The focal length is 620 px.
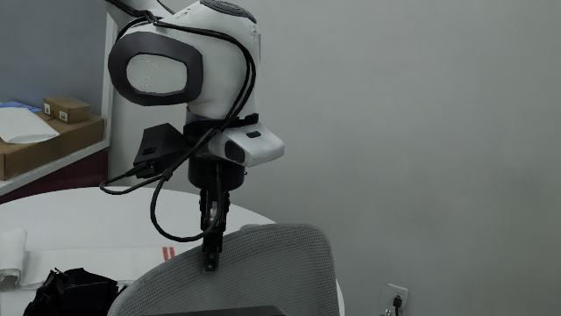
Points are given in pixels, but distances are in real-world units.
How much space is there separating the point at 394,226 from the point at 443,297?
0.865ft

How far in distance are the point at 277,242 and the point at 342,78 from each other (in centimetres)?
93.8

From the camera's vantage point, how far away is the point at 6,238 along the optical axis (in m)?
1.295

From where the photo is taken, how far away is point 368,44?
1737 mm

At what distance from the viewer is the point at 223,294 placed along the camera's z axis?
2.863 feet

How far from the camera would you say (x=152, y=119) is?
2.042 meters

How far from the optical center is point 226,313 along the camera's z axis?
18.34 inches

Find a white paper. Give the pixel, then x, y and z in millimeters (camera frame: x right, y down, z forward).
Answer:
[29, 127], at (-722, -87, 1780)

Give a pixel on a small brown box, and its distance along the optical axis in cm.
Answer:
(65, 112), 191.6 cm

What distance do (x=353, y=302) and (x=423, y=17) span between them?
911 millimetres

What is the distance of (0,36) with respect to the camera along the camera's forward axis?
2.096m

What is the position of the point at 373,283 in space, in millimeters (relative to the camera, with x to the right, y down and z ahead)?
(293, 392, 1944)

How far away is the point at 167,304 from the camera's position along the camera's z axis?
79.0cm

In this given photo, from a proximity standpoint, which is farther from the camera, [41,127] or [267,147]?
[41,127]

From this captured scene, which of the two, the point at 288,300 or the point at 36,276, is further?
the point at 36,276

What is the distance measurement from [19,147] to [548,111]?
4.674 feet

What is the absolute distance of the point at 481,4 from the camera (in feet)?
5.286

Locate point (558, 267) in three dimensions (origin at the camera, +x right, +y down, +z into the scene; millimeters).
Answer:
(782, 306, 1738)
